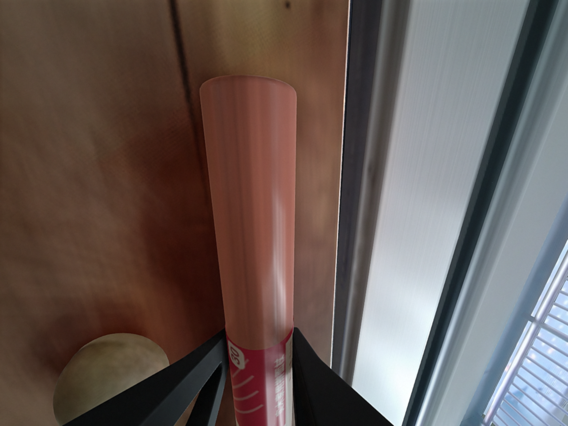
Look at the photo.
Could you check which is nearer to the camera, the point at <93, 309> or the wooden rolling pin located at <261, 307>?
The wooden rolling pin located at <261, 307> is closest.
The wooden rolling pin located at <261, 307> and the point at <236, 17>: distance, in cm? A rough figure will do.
Straight line: 11 cm.
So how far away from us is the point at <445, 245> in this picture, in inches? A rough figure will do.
It's about 7 in away.
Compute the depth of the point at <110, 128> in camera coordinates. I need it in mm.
Estimated at 76 mm.
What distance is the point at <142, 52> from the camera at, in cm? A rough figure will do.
That's 7 cm.
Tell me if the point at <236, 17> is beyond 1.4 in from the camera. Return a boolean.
True
